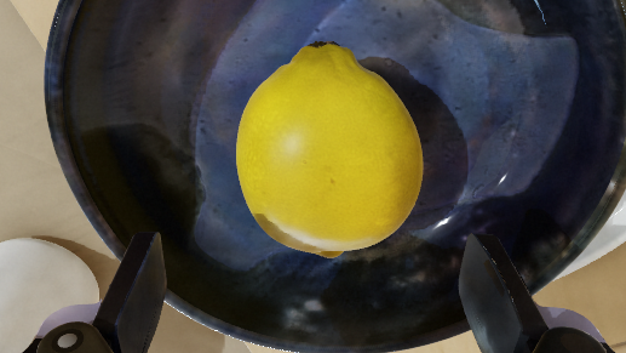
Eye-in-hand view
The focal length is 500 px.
**Question:** how far away is the point at (x=511, y=56) from the camera in this shot
No need to be exact.
**Answer:** Roughly 19 cm.

**Question:** Please report the distance between the lens and the yellow lemon @ (x=339, y=125). No need to be exact.
**Answer:** It's about 15 cm away.

**Question:** Calculate the distance from the point at (x=428, y=227) to the yellow lemon @ (x=339, y=125). No need to be exact.
**Answer:** Best guess: 9 cm.

